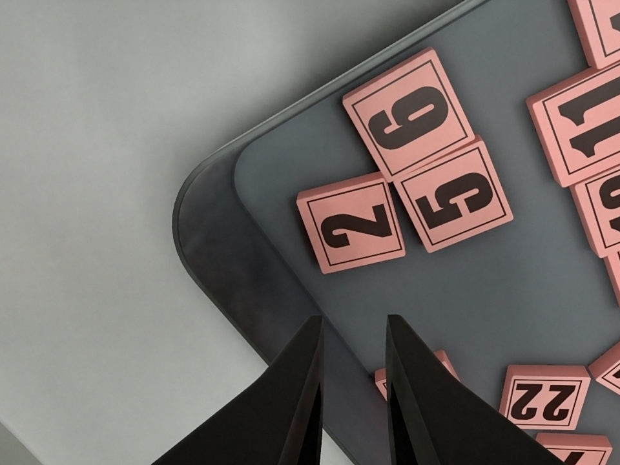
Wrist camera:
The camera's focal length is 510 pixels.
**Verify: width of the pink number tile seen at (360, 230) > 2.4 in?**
No.

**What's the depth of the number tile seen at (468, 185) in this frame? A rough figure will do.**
Around 16 cm.

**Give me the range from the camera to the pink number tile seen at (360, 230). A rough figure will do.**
Around 17 cm.

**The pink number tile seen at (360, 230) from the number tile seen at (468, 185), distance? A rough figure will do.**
Around 4 cm.

